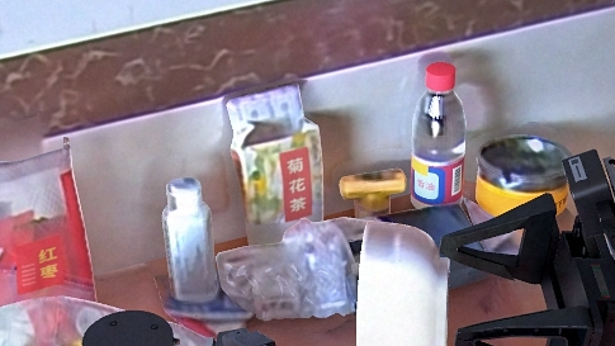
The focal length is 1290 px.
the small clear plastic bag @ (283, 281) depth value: 4 feet
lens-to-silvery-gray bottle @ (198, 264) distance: 4 feet
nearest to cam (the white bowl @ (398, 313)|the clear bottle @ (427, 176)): The white bowl
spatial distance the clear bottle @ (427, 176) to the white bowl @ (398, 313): 2 feet
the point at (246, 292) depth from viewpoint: 4 feet
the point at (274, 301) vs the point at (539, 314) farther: The point at (274, 301)
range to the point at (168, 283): 4 feet
